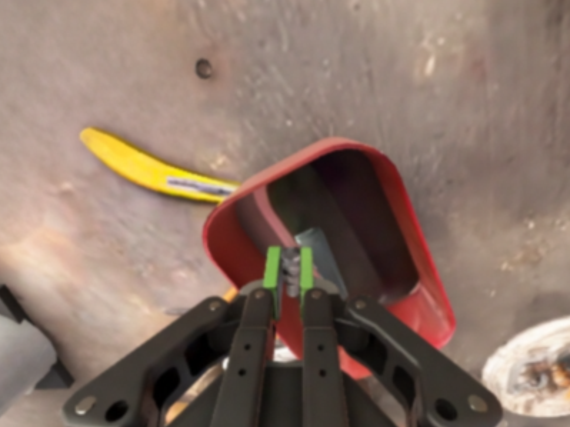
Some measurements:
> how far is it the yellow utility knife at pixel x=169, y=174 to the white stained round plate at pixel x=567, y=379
507 millimeters
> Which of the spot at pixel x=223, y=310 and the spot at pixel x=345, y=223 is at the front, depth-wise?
the spot at pixel x=223, y=310
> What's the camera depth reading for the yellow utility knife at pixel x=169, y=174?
226 millimeters
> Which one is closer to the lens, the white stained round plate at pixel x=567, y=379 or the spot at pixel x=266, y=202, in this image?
the spot at pixel x=266, y=202
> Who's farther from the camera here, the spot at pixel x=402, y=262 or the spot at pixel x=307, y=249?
the spot at pixel x=402, y=262
